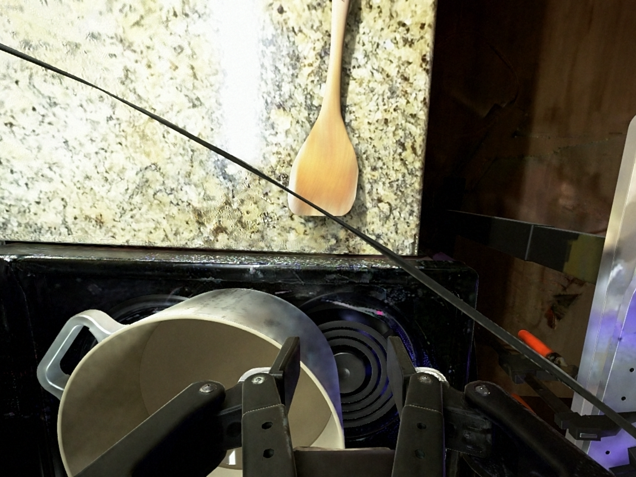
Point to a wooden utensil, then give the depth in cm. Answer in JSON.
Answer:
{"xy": [312, 177], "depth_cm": 35.0}

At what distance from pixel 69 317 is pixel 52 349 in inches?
6.17

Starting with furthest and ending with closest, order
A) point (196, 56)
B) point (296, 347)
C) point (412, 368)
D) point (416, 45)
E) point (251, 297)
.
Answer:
1. point (196, 56)
2. point (416, 45)
3. point (251, 297)
4. point (296, 347)
5. point (412, 368)

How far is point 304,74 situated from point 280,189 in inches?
5.80

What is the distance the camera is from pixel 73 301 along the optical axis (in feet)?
1.222

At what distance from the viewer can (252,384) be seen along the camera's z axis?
0.341 feet

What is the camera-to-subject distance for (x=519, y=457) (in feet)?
0.247

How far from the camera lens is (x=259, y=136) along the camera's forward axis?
14.48 inches

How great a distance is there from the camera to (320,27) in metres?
0.338

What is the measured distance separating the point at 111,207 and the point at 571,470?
0.497 meters

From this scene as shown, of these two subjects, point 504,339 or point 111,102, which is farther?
point 111,102

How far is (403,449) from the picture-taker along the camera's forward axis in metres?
0.068

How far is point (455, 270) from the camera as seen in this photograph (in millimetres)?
310

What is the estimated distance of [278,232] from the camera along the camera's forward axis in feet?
1.266

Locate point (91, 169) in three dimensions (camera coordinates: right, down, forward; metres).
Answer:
(-0.302, -0.094, 0.401)

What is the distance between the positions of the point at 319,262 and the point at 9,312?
377 millimetres

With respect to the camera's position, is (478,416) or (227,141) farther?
(227,141)

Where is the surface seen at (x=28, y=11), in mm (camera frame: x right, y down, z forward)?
(-356, -282, 377)
